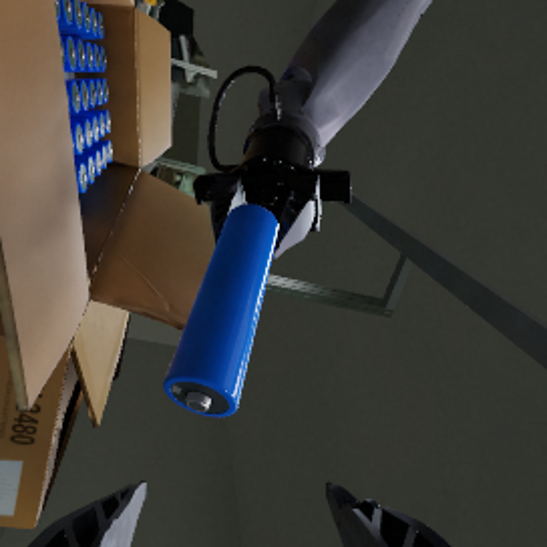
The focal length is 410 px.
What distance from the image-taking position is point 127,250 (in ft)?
1.40

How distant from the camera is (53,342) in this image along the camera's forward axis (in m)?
0.22

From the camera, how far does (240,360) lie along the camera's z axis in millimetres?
223

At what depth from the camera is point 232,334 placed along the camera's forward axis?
0.22 meters

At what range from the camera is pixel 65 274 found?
0.24 metres

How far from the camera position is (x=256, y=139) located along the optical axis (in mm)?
381

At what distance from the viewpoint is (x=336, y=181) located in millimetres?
343

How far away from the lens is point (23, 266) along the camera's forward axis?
0.574 ft

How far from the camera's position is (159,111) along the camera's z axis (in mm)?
746
